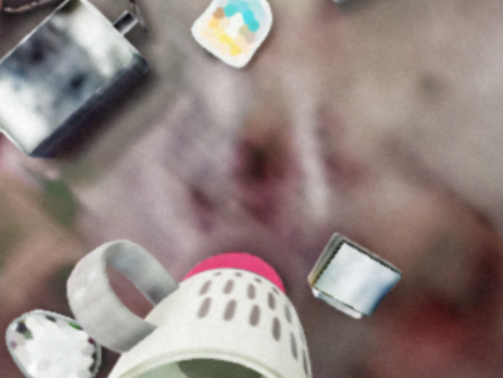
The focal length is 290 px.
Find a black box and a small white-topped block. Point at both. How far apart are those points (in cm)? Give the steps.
Black box: pixel (49, 84), depth ≈ 19.5 cm
Small white-topped block: pixel (345, 259), depth ≈ 19.7 cm
Offset across the image ≈ 23.7 cm
Depth offset = 19.7 - 19.5 = 0.2 cm
Straight-line distance = √(offset across the image² + depth offset²) = √(23.7² + 0.2²) = 23.7 cm
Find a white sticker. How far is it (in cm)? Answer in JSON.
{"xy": [73, 359], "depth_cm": 22.3}
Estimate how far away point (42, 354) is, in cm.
22.1
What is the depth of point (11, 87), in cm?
19.4
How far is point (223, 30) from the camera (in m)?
0.222
